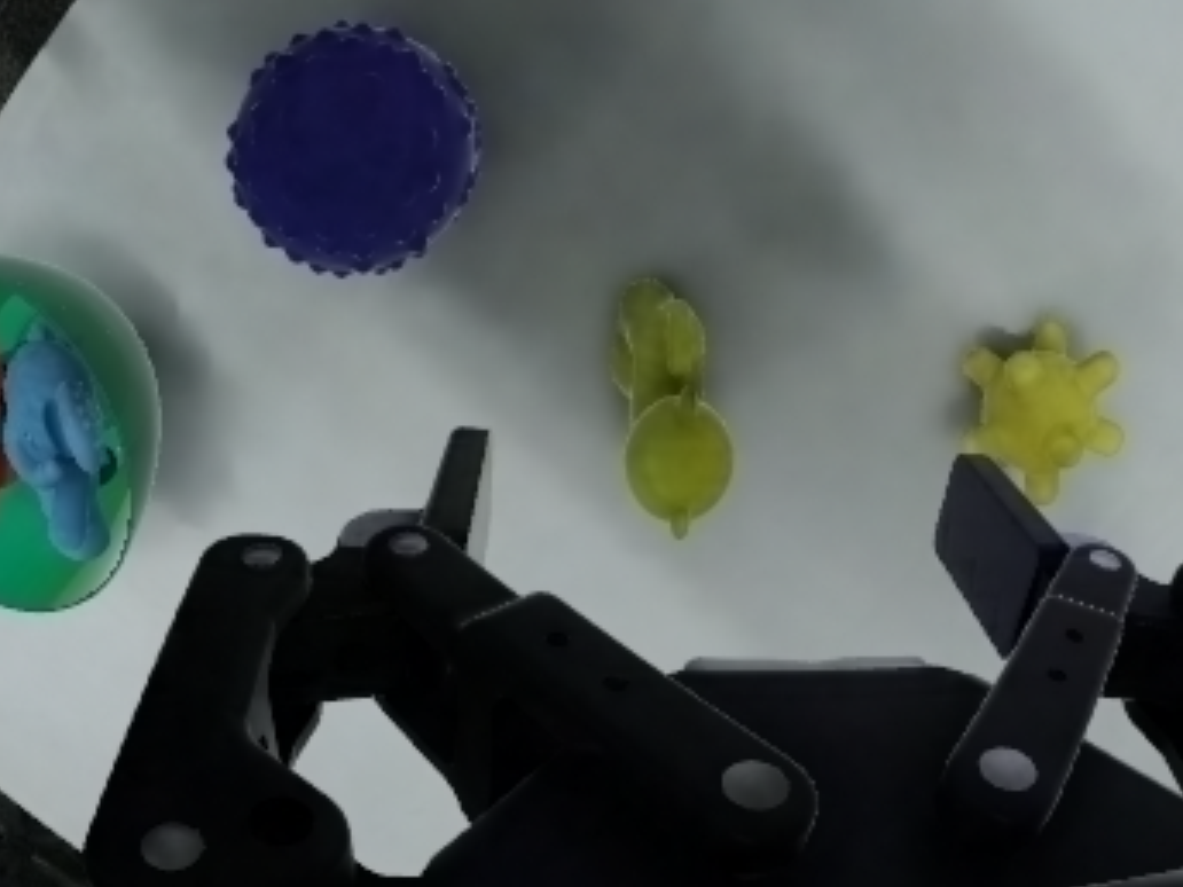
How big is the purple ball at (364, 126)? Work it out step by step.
Physical size ≈ 7.9 cm
Edges: (306, 263), (404, 34)
Apparent size = √((404 − 306)² + (263 − 34)²) = 249 px
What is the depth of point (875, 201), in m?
0.33
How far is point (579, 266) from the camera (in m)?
0.35
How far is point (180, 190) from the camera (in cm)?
33.9
